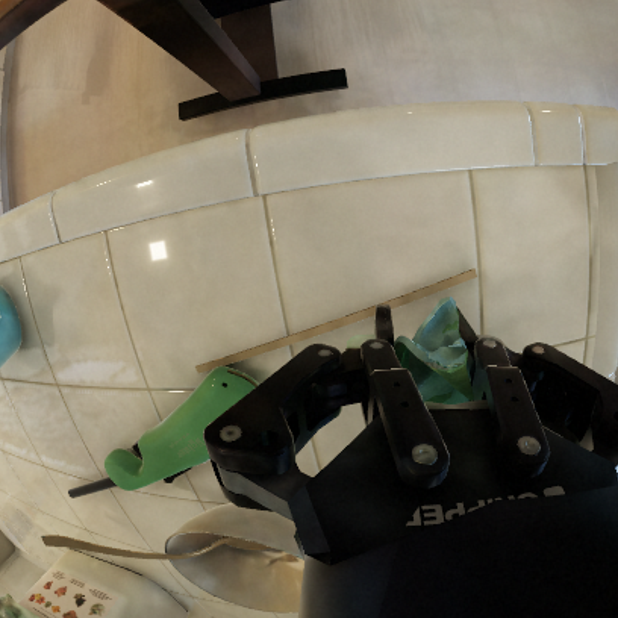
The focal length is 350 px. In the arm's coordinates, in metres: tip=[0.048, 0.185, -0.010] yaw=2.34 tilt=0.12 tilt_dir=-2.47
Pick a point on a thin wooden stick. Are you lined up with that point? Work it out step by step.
Thin wooden stick: at (243, 355)
Where the gripper would land: (409, 311)
Error right in the image ≈ -0.096 m
Error up in the image ≈ -0.028 m
Image right, in the arm's axes = (cos(yaw), sin(yaw)) = (cos(2.34), sin(2.34)) = (-0.696, 0.718)
Image up, in the arm's axes = (-sin(yaw), cos(yaw)) = (-0.718, -0.696)
Move = error right × image right + error up × image up = -0.096 × (-0.696, 0.718) + (-0.028) × (-0.718, -0.696) = (0.087, -0.049) m
Goal = tip + move = (0.048, 0.185) + (0.087, -0.049) = (0.135, 0.136) m
Distance to move = √(0.087² + (-0.049)²) = 0.100 m
Lined up (within 0.02 m)? 0.100 ≥ 0.02, so no
